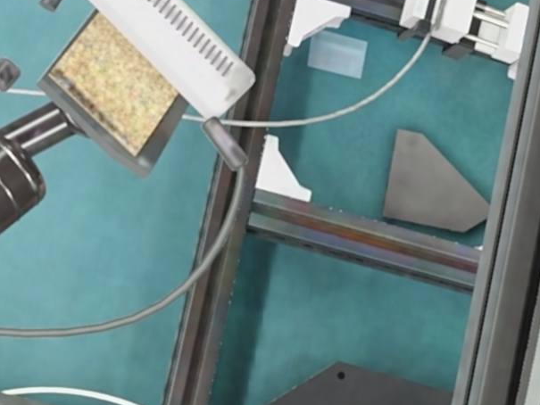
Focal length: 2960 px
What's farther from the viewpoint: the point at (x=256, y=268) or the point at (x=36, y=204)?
point at (x=256, y=268)
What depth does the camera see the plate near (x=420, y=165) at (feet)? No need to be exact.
5
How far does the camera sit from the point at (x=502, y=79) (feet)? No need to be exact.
5
